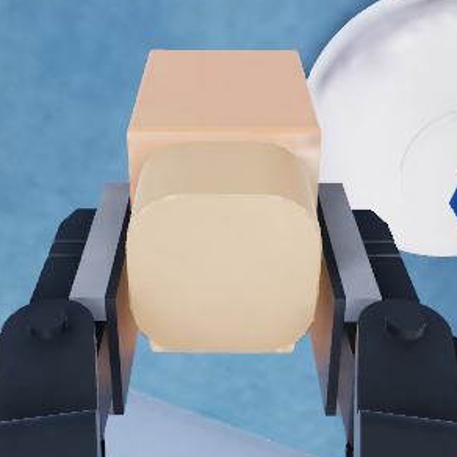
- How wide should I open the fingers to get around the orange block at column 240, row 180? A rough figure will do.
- 3 cm
